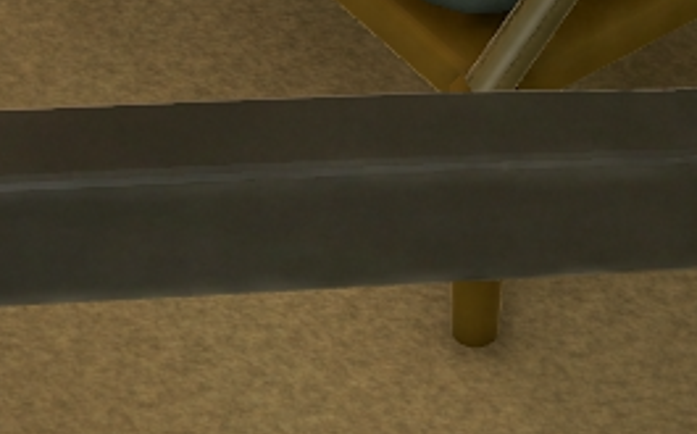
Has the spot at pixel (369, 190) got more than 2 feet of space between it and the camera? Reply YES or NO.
NO.

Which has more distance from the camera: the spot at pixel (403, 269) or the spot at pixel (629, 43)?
The spot at pixel (629, 43).

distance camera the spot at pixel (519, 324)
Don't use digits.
Six feet.

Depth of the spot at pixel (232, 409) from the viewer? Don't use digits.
Six feet.

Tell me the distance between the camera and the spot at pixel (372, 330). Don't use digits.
Six feet.

